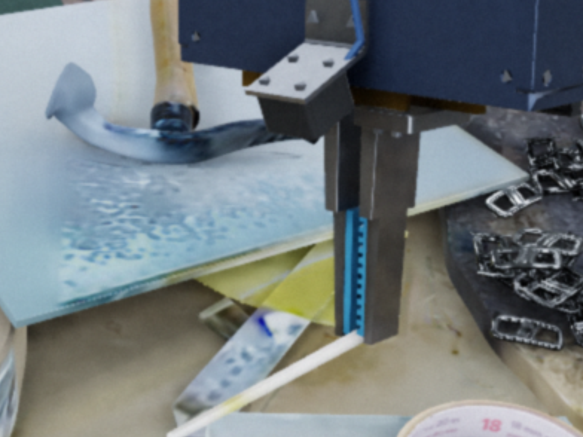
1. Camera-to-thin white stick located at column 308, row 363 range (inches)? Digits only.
19.7
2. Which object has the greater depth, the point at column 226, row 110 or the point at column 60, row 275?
point at column 226, row 110
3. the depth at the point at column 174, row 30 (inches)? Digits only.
30.1
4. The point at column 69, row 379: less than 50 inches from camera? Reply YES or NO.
YES
